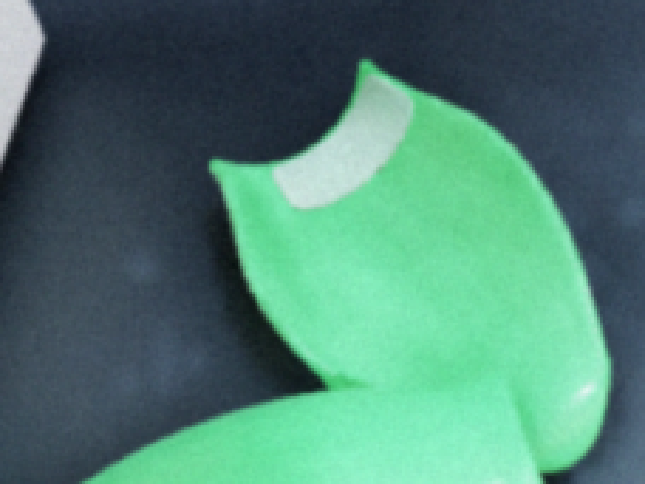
Relative to the camera, the husk leaf at (448, 258) sits at a depth of 3.5 in.
The spot at (606, 120) is at a depth of 4.3 in.
From where the picture was taken, the spot at (462, 114) is about 3.4 in away.
Along the camera's viewing axis, the spot at (377, 326) is 3.3 in out.
Of the spot at (581, 182) and the spot at (547, 315), the one farther from the camera is the spot at (581, 182).
The camera sees the spot at (422, 97) at a depth of 3.6 in.
From the viewpoint of this photo, the spot at (507, 174) is 3.3 in away.
In the real scene, the spot at (462, 114) and the husk leaf at (448, 258) are separated by 0.7 in, point to point.
